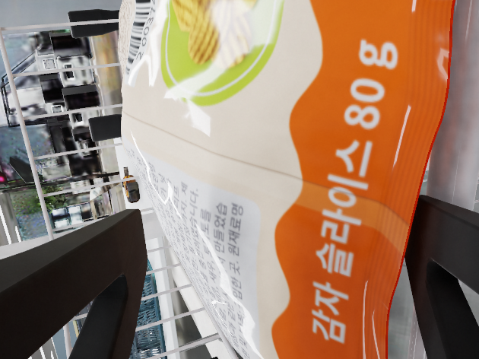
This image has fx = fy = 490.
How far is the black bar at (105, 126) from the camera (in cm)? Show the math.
True size ≈ 7.1 cm
Endpoints: (104, 115), (107, 139)
Size in pixels = √((107 - 104)² + (139 - 115)²) = 24 px
Depth = focal length · true size / size in pixels = 490 · 7.1 / 24 = 145.0 cm
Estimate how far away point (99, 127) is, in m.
1.404
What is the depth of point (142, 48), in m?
0.145
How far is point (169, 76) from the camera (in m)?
0.126
